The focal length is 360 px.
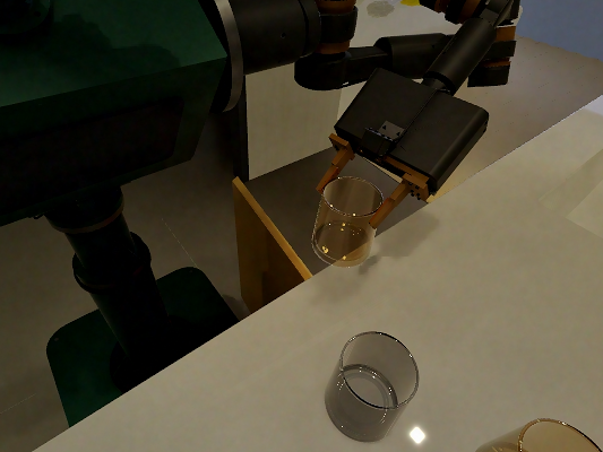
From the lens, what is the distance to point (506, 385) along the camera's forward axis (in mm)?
413

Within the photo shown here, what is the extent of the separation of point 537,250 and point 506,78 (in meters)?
0.338

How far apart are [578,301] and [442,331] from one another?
8.27 inches

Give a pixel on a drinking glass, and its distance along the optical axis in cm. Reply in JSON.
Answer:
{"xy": [341, 223], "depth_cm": 40.2}

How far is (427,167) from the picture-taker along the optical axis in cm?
37.6

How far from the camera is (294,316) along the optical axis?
0.452 metres

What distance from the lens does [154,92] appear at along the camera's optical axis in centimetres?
33.3

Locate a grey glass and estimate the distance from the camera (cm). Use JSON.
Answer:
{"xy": [380, 366], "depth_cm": 39.0}

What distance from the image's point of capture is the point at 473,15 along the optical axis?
42.8 centimetres

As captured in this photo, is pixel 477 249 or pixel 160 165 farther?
pixel 477 249

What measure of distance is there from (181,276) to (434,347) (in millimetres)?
968

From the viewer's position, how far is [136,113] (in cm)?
34.3

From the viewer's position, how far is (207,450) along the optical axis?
34.2cm

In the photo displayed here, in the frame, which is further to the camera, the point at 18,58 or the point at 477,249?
the point at 477,249

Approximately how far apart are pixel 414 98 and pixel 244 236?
76.2cm

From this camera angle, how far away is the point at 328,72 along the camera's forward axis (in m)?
0.557

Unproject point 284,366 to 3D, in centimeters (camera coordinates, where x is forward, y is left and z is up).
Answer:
(40.6, 2.0, -16.0)

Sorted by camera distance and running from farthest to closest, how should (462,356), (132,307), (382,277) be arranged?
1. (132,307)
2. (382,277)
3. (462,356)

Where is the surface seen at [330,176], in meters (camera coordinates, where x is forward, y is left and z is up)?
(0.430, -0.034, 0.059)
